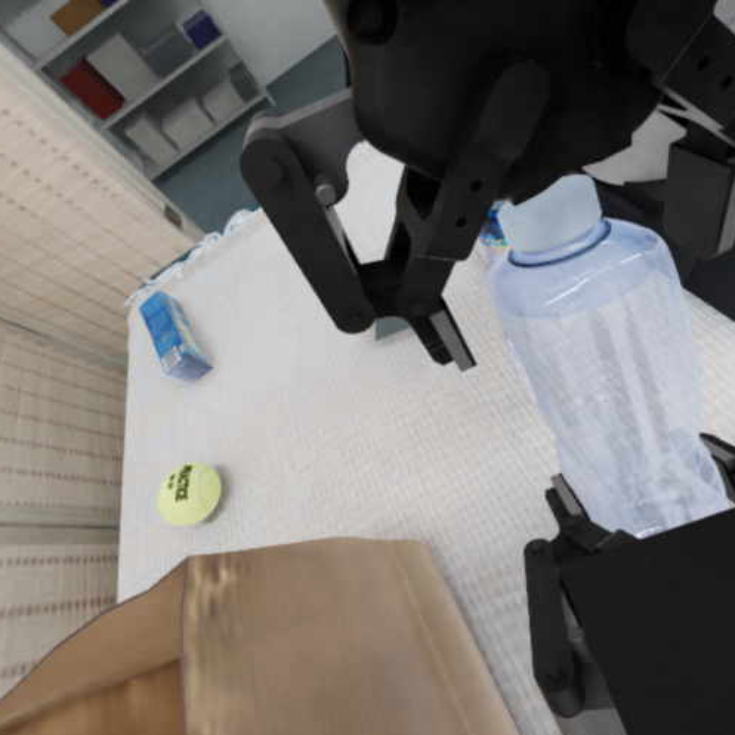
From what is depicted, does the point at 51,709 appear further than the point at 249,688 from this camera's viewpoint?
Yes

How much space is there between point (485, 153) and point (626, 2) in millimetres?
33

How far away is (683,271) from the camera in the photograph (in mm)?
544

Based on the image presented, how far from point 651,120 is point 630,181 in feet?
0.23

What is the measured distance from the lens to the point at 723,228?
0.334 ft

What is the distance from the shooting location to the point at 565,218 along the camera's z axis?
10.1cm

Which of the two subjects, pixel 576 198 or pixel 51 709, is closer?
pixel 576 198

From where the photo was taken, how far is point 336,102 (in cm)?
6.8

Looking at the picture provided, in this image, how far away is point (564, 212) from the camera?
0.327 ft

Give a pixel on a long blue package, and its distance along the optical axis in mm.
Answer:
(166, 332), 611 mm

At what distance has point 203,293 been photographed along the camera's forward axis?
27.18 inches

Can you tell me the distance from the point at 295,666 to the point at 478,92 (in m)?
0.19

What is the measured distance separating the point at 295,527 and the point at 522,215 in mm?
415

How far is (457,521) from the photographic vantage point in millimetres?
367

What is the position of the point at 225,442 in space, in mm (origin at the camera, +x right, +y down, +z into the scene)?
(-187, 83, 531)

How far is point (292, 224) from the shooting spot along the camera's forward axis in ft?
0.26

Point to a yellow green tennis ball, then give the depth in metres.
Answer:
(181, 507), 0.446 metres

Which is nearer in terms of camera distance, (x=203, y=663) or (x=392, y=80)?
(x=392, y=80)

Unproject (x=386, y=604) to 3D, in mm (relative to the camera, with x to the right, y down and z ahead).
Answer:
(14, 129, 244)
